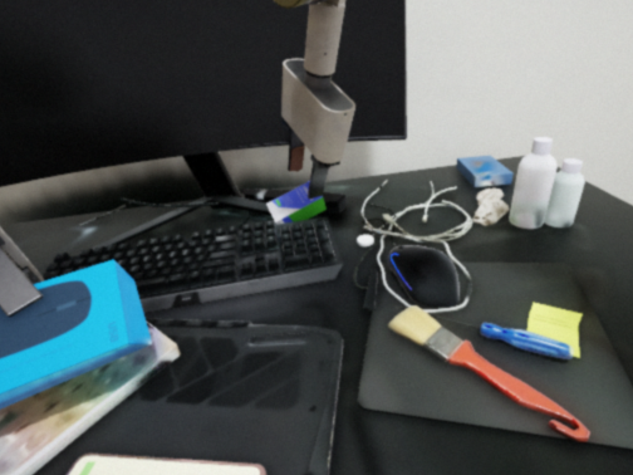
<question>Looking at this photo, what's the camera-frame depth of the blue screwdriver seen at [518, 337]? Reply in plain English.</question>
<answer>By my estimate, the blue screwdriver seen at [518, 337] is 36.3 centimeters from the camera.</answer>
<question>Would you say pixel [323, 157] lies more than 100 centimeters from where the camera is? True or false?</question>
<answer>false</answer>
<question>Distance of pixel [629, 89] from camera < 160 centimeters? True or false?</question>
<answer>true</answer>
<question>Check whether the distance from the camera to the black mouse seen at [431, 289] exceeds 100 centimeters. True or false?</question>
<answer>false</answer>
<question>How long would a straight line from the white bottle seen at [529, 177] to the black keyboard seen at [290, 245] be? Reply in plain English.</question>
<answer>The distance of the white bottle seen at [529, 177] from the black keyboard seen at [290, 245] is about 37.4 centimeters.</answer>
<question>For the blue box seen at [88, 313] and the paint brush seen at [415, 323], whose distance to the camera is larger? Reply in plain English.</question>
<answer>Depth comparison of the blue box seen at [88, 313] and the paint brush seen at [415, 323]: the farther is the paint brush.</answer>
